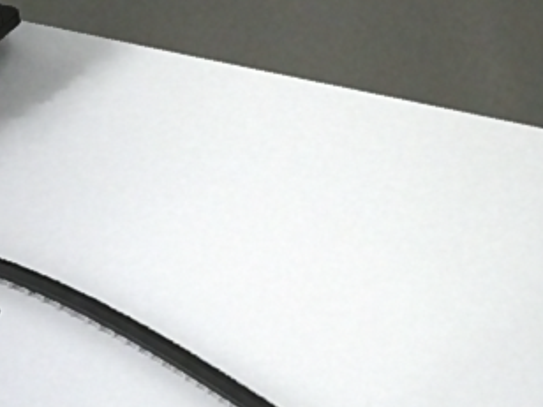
Do you think point (369, 99) or point (453, 300) is closer to the camera? Tell me briefly.
Answer:
Point (369, 99) and point (453, 300) differ in depth, and the closer of them is point (453, 300).
What's the distance from my viewpoint to point (274, 7)? Tell me briefly.
Answer:
In this image, the depth of point (274, 7) is roughly 110.4 cm.
Compared with point (498, 148), is point (536, 4) closer to the camera? Return a boolean.
Answer:
false
how far apart point (498, 148) and point (43, 355)
Tell me briefly.
Answer:
As the crow flies, point (498, 148) to point (43, 355) is 14.0 cm.
Measure how far point (348, 342) and point (369, 99) are from each other. Tell me briefly.
Answer:
Point (348, 342) and point (369, 99) sit about 11.4 cm from each other.
Camera-to-point (43, 355) range? Tell me briefly.
Answer:
From the viewpoint of this photo, point (43, 355) is 46.0 cm away.
Report the depth value at point (348, 342). Tell me briefly.
Answer:
The distance from the camera to point (348, 342) is 45.2 cm.
Report the point-to-point distance between point (274, 7) and point (453, 300). Tell me briefly.
Answer:
The estimated distance from point (453, 300) to point (274, 7) is 65.7 cm.
